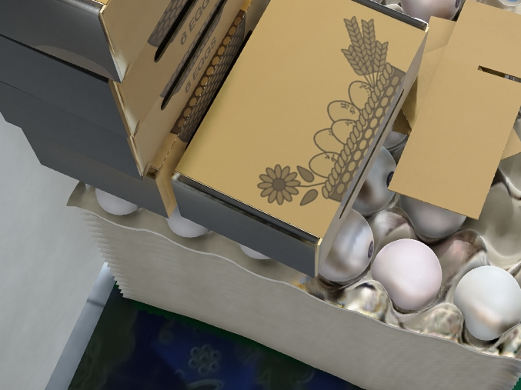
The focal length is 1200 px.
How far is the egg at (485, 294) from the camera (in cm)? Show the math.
Real size: about 4.0 cm
Opposite edges: (472, 270), (506, 330)
Size in the image = sqrt((506 - 472)^2 + (330 - 270)^2) = 69 px
Depth = focal length * real size / size in the image = 1200 * 4.0 / 69 = 69.6 cm
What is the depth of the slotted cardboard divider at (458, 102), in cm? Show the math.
Real size: about 5.7 cm
Opposite edges: (427, 91), (514, 123)
Size in the image = sqrt((514 - 427)^2 + (123 - 91)^2) = 93 px
Depth = focal length * real size / size in the image = 1200 * 5.7 / 93 = 73.5 cm
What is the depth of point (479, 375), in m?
0.773
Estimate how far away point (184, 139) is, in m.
0.687
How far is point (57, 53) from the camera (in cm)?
55.2
